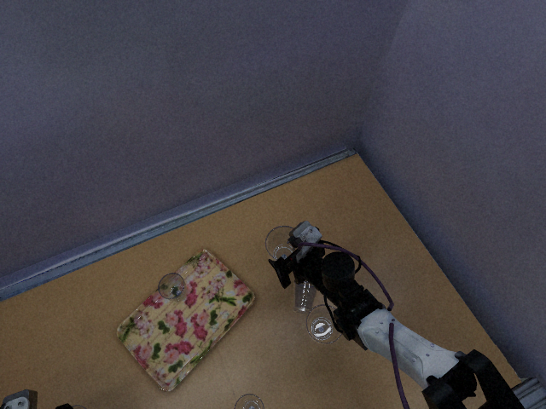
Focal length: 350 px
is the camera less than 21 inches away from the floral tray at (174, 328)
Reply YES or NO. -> NO.
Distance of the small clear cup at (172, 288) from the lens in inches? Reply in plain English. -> 35.6 inches or so.
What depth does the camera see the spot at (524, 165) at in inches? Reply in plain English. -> It's 25.1 inches away.
